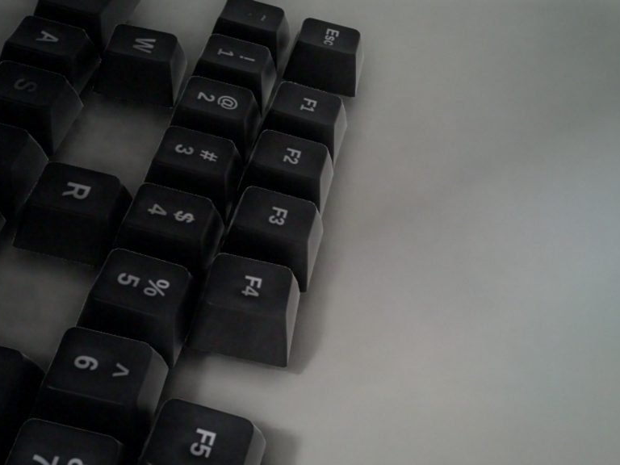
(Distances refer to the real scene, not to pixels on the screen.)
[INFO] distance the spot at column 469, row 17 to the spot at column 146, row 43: 11 centimeters
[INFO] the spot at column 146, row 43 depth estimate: 20 centimeters
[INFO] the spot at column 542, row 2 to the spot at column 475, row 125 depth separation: 5 centimeters
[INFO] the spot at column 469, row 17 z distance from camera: 27 centimeters
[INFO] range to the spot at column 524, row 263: 20 centimeters
